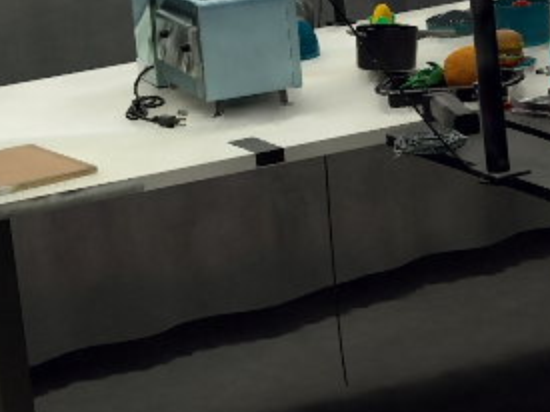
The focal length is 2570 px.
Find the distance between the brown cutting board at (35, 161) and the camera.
4.3 m
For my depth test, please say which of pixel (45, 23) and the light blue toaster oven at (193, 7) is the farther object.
pixel (45, 23)
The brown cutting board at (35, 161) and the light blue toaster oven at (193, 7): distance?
0.4 m
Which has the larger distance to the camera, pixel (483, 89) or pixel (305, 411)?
pixel (305, 411)
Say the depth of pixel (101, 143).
4.4 m
